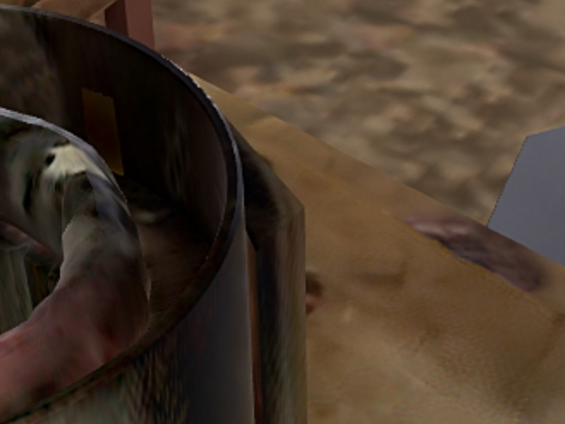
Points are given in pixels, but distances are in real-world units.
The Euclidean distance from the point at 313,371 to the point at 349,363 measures 12 mm.
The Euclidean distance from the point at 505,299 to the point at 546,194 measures 855 mm.
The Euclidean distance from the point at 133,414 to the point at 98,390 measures 13 mm.
